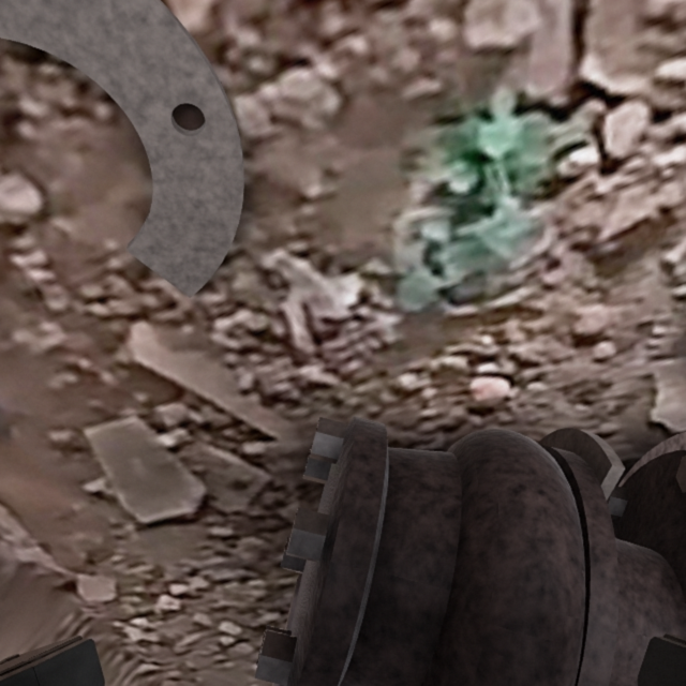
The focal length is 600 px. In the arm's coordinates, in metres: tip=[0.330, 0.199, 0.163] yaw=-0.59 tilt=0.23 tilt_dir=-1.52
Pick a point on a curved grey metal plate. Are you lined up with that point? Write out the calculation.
Curved grey metal plate: at (120, 41)
Spot straight below the gripper: (314, 319)
Gap right in the image ~ -0.035 m
Gap up in the image ~ 0.070 m
Image right, in the arm's axes = (cos(yaw), sin(yaw)) = (cos(-0.59), sin(-0.59)) = (0.831, -0.556)
Image up, in the arm's axes = (-sin(yaw), cos(yaw)) = (0.556, 0.831)
Move = gap right * image right + gap up * image up = -0.035 * (0.831, -0.556) + 0.070 * (0.556, 0.831) = (0.010, 0.078) m
Goal = tip + move = (0.330, 0.199) + (0.010, 0.078) = (0.340, 0.277) m
Distance to move = sqrt(0.010**2 + 0.078**2) = 0.079 m
Lined up (within 0.02 m)? 0.079 >= 0.02, so no
